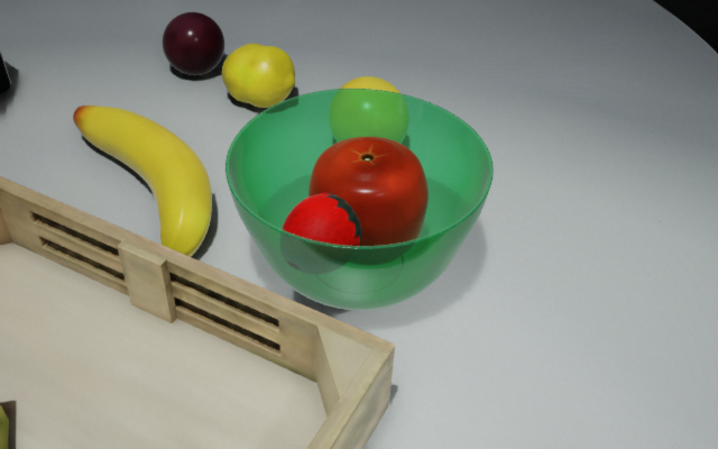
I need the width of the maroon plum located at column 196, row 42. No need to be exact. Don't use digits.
two inches
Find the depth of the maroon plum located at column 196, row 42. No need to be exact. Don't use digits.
twenty-four inches
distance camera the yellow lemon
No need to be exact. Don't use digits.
twenty-three inches
